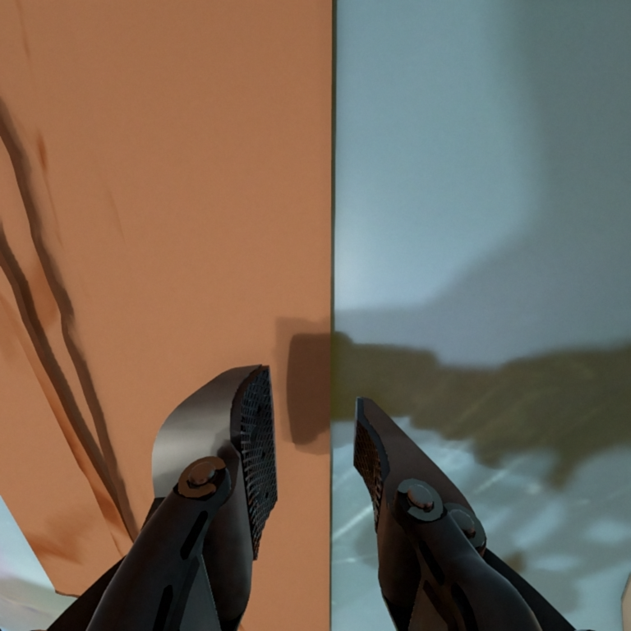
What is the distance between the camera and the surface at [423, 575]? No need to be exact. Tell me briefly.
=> The depth of the surface at [423, 575] is 2 in.
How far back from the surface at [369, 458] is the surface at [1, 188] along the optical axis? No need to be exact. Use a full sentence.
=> The camera's distance to the surface at [1, 188] is greater than its distance to the surface at [369, 458] by 1 in.
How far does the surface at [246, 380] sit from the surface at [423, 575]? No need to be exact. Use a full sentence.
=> The estimated distance from the surface at [246, 380] to the surface at [423, 575] is 2 in.
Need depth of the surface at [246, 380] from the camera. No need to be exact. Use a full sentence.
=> From the lens, the surface at [246, 380] is about 3 in away.
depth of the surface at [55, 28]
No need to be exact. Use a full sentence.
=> The surface at [55, 28] has a depth from the camera of 3 in.
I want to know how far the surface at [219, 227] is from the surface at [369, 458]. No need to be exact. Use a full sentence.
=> The segment joining the surface at [219, 227] and the surface at [369, 458] has a length of 4 in.
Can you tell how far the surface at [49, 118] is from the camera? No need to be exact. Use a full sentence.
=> The surface at [49, 118] appears at a camera distance of 4 in.
